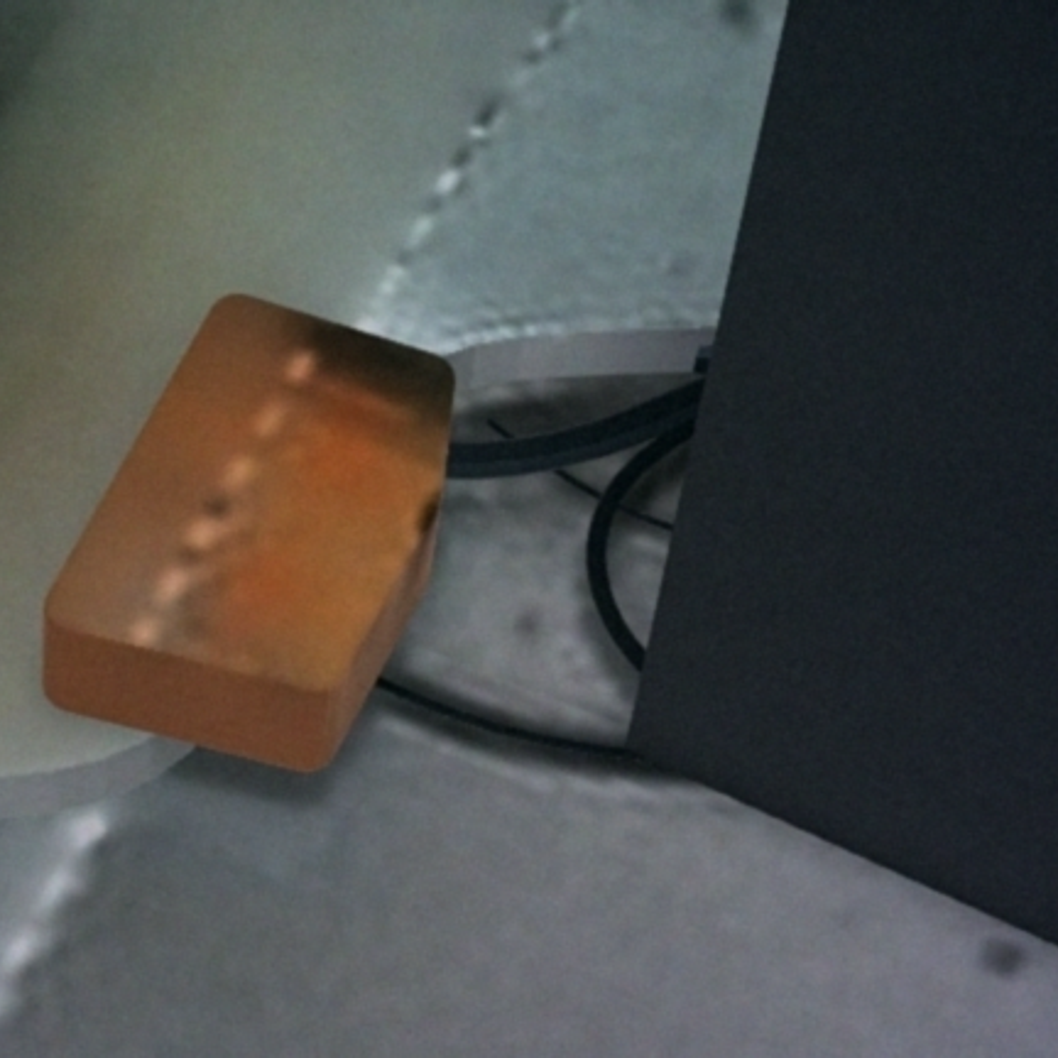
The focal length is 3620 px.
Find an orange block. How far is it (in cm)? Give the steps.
Position in the image: (157, 598)
Endpoints: (158, 734), (376, 335)
Size in the image = √((376 − 158)² + (734 − 335)²) = 455 px
Real size ≈ 12.2 cm
Distance = focal length × real size ÷ size in the image = 3620 × 12.2 ÷ 455 = 97.1 cm
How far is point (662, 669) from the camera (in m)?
0.913
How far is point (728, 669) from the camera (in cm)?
89.9
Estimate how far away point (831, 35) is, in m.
0.729
